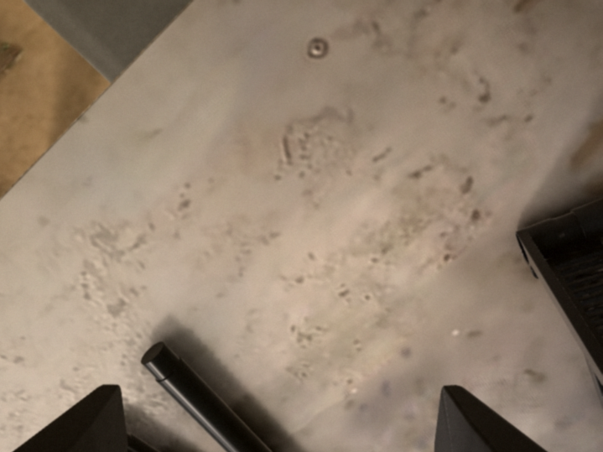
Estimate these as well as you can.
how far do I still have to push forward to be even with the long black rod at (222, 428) 209 millimeters
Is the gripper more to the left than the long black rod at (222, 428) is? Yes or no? No
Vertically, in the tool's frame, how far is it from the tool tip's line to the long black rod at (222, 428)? 191 millimeters down
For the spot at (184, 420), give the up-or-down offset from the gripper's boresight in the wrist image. 201 millimeters down
